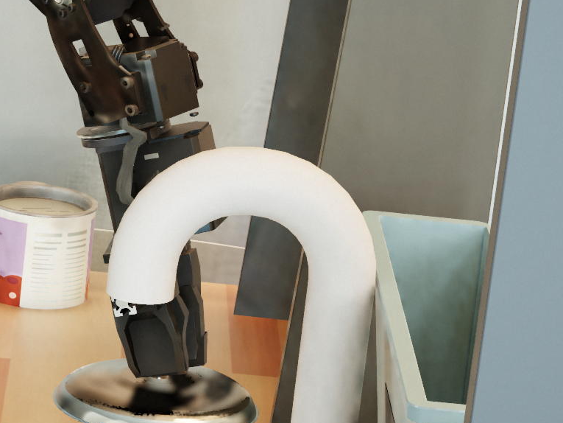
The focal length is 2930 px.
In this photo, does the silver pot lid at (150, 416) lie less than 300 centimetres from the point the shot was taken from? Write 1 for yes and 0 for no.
1
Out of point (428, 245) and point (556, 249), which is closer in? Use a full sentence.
For point (428, 245) versus point (556, 249), closer to the camera is point (556, 249).
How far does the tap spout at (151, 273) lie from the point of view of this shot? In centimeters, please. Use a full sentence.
The tap spout at (151, 273) appears at a camera distance of 113.0 centimetres.
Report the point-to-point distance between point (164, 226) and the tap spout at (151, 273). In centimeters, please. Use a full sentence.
The distance separating point (164, 226) and the tap spout at (151, 273) is roughly 2.0 centimetres.
